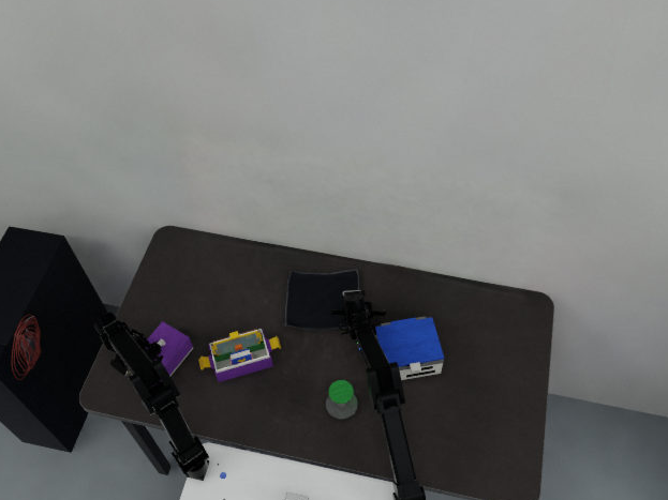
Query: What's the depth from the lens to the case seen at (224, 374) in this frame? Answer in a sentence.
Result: That's 220cm.
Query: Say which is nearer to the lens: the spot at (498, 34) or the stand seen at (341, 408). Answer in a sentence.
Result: That's the spot at (498, 34).
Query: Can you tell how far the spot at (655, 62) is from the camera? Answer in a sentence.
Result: I'd estimate 159cm.
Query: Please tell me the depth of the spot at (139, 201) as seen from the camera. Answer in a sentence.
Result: The camera is 253cm from the spot at (139, 201).
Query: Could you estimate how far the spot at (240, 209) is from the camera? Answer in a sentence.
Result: Its depth is about 242cm.
